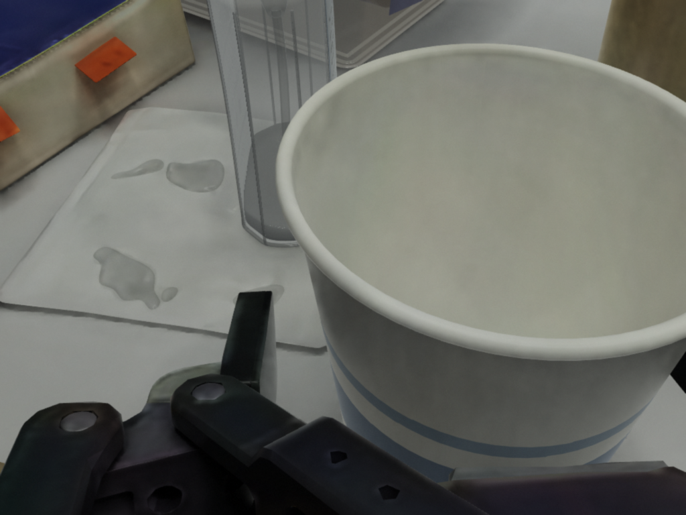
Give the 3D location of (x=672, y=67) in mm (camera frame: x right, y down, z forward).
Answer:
(115, -66, 259)

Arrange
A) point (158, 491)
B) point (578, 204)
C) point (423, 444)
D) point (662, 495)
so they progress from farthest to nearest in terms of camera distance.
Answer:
point (578, 204) > point (423, 444) > point (158, 491) > point (662, 495)

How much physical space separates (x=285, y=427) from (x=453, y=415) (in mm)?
38

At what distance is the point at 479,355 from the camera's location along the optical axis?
0.11 m

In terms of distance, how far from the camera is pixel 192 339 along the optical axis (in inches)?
10.14

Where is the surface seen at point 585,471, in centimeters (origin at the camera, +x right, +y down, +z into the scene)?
(3.2, 2.9, 10.0)

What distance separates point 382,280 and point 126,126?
193 mm

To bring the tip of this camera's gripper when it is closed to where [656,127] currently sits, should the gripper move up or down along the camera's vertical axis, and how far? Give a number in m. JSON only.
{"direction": "up", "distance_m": 0.036}

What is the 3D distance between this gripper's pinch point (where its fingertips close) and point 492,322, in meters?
0.05

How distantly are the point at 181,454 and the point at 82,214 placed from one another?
0.703ft

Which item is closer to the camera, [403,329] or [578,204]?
[403,329]

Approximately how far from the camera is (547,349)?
0.349ft

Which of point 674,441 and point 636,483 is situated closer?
point 636,483

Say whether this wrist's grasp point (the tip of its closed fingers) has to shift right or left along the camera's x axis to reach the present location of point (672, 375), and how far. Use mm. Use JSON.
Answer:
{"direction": "right", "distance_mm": 43}

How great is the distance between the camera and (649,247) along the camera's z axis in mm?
165

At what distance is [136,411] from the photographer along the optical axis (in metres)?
0.24

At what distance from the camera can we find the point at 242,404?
11.0cm

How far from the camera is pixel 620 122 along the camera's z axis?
0.531ft

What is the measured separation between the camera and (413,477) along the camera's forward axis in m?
0.09

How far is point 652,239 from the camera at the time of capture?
163 millimetres

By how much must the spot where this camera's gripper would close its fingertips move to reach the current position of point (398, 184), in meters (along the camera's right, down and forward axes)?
(-0.013, -0.028, 0.011)

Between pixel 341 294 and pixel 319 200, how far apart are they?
40 millimetres

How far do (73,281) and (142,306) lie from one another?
3.1cm

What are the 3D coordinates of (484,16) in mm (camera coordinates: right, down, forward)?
(79, -134, 416)

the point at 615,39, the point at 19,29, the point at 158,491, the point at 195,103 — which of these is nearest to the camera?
the point at 158,491

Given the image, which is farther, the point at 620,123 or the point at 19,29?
the point at 19,29

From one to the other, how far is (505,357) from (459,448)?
34 millimetres
